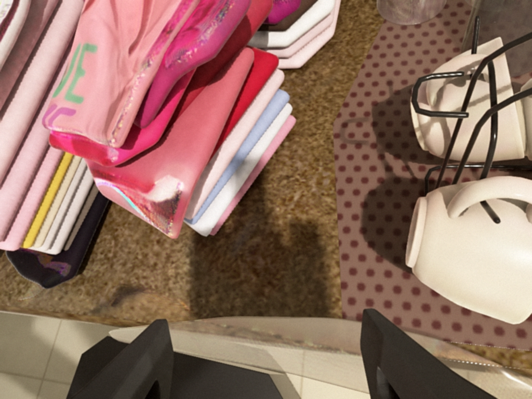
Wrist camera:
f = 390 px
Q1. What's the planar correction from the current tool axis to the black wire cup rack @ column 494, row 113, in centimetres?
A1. right by 10.8, then up by 3.4

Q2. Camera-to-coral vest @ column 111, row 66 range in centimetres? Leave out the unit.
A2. 24.8

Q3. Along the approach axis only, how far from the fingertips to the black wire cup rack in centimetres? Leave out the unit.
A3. 9.6

